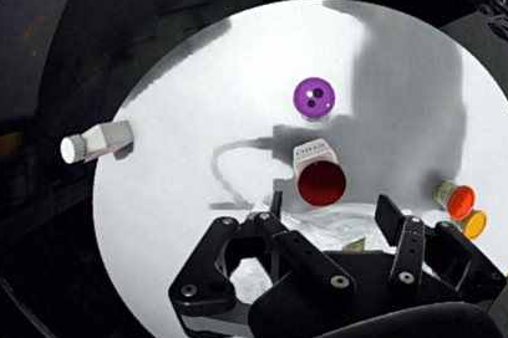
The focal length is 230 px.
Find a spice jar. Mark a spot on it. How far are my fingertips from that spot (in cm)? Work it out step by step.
Where the fingertips would meet: at (329, 200), depth ≈ 16.9 cm
Spice jar: at (325, 152), depth ≈ 21.4 cm
Ahead = object depth - fingertip depth = 21.4 - 16.9 = 4.5 cm
Right of the fingertips ≈ 0.5 cm
Down from the fingertips ≈ -4.0 cm
Straight-line distance = √(ahead² + right² + down²) = √(4.5² + 0.5² + (-4.0)²) = 6.0 cm
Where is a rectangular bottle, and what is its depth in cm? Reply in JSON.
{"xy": [120, 136], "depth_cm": 26.9}
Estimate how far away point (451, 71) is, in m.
0.249
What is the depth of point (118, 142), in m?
0.265
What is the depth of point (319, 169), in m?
0.193
